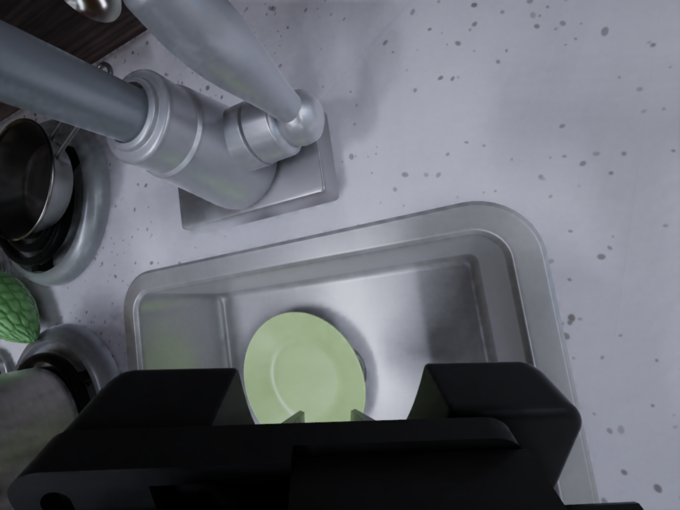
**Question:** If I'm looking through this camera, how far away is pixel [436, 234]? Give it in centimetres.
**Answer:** Approximately 13.0 cm

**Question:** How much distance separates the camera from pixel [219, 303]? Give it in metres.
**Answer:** Approximately 0.255 m

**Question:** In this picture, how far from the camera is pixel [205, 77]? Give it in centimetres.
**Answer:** Approximately 8.0 cm

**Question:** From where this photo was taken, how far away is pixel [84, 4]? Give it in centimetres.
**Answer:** Approximately 15.7 cm

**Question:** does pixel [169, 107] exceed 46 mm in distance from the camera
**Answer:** Yep

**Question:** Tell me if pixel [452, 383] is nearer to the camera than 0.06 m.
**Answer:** Yep

